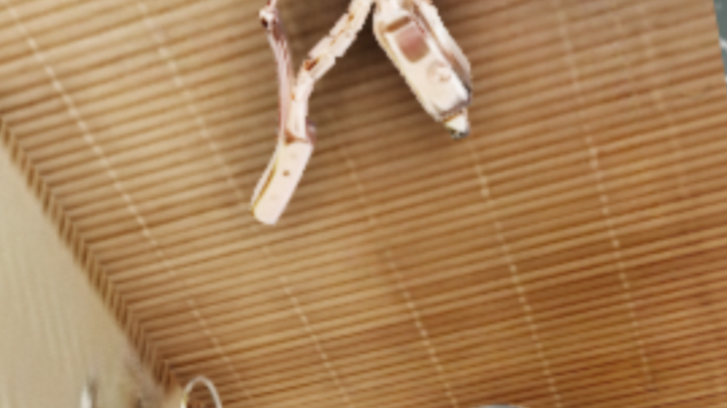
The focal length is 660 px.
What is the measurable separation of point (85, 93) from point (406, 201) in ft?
0.223

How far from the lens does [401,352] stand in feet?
0.554

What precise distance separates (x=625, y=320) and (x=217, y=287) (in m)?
0.097

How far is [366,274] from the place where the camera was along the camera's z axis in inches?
6.20

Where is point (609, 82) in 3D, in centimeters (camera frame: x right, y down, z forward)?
(4.9, -2.4, 12.3)

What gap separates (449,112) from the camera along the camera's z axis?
0.368ft

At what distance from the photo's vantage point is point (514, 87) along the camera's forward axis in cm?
12.7

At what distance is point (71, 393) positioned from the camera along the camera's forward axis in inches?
5.97

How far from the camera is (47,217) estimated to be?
0.510ft

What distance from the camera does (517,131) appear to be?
13.2 cm

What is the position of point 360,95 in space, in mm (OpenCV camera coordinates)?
(1, -22, 134)

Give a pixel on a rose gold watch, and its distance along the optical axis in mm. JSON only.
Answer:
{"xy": [404, 12], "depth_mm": 105}

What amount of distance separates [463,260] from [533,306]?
0.021 meters

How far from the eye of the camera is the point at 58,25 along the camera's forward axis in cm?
13.7
